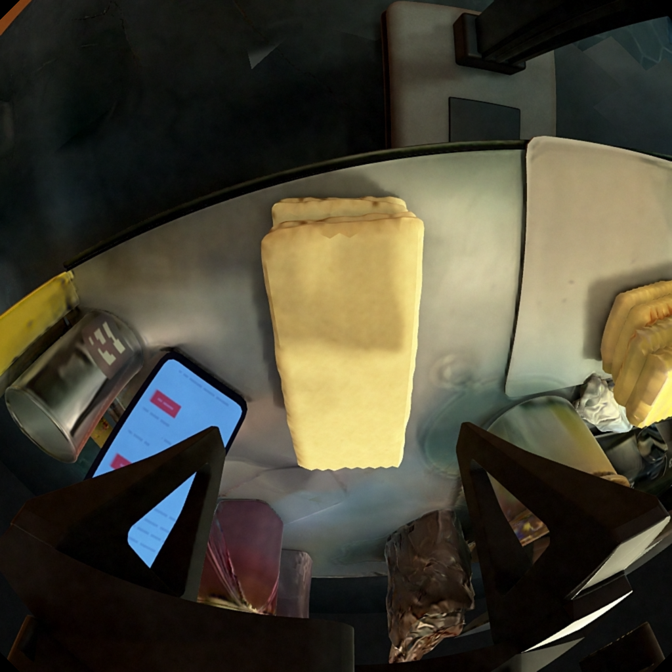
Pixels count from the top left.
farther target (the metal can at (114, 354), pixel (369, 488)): pixel (369, 488)
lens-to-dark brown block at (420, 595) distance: 29.6cm
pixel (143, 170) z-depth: 86.4cm
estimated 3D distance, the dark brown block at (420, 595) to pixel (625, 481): 28.7cm
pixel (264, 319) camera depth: 21.3cm
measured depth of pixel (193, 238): 18.3cm
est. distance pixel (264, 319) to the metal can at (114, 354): 12.3cm
